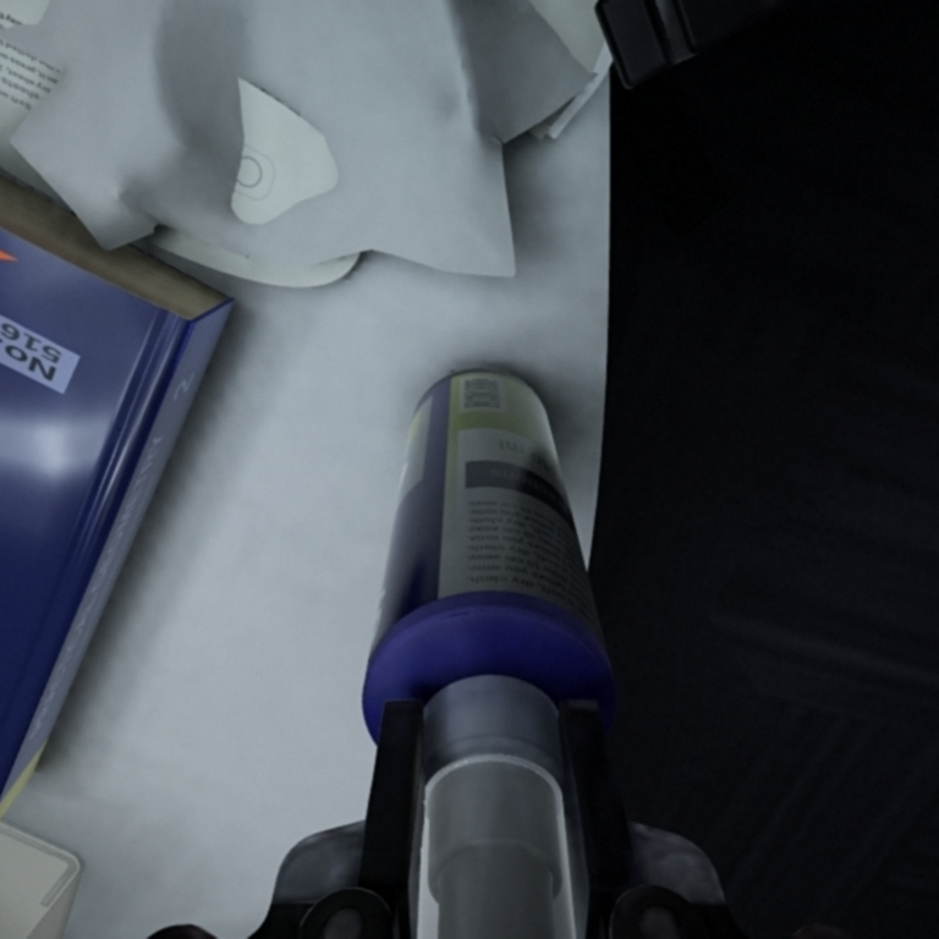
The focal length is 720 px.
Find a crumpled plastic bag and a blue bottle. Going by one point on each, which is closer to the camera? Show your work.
Crumpled plastic bag: pixel (390, 81), depth ≈ 20.8 cm
Blue bottle: pixel (445, 602), depth ≈ 13.5 cm
Depths: 13.5 < 20.8
Closer to the camera: blue bottle
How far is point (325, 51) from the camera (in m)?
0.21
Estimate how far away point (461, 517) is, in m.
0.16
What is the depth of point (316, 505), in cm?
28.0
